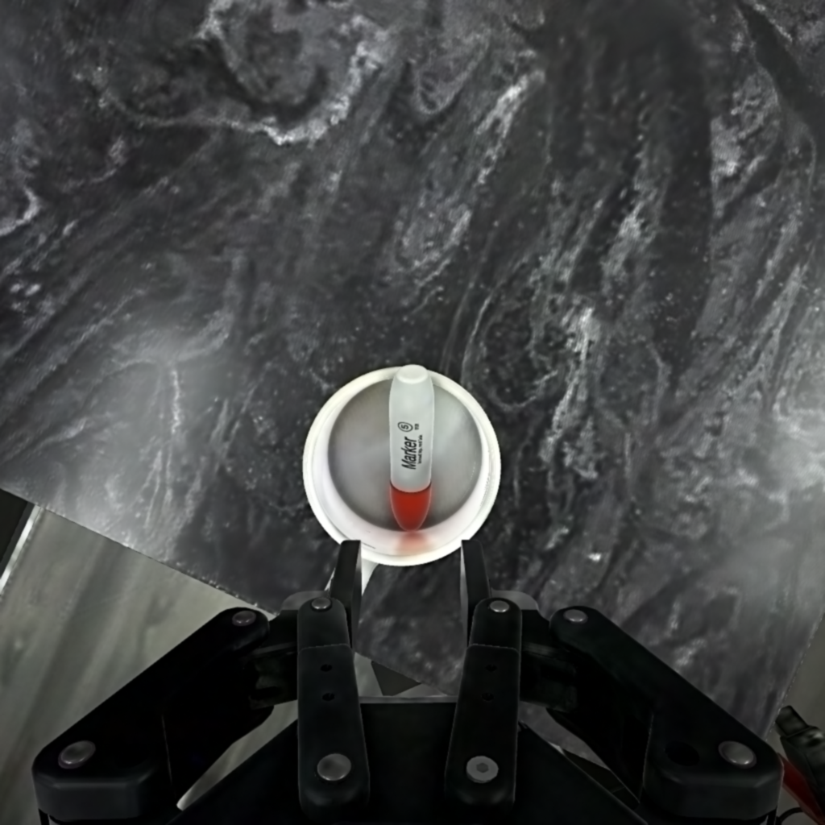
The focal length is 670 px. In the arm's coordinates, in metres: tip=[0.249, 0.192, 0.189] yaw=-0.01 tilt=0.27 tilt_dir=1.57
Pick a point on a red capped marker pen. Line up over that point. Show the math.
Red capped marker pen: pixel (414, 420)
Where the gripper would land: (412, 505)
Error right in the image ≈ 0.002 m
Error up in the image ≈ 0.047 m
Image right, in the arm's axes = (cos(yaw), sin(yaw)) = (cos(-0.01), sin(-0.01)) = (1.000, -0.010)
Image up, in the arm's axes = (-sin(yaw), cos(yaw)) = (0.010, 1.000)
Move = error right × image right + error up × image up = 0.002 × (1.000, -0.010) + 0.047 × (0.010, 1.000) = (0.002, 0.047) m
Target = tip + move = (0.249, 0.192) + (0.002, 0.047) = (0.251, 0.239) m
Length of the move = √(0.002² + 0.047²) = 0.047 m
Lined up to begin with (within 0.02 m)? 0.047 ≥ 0.02, so no
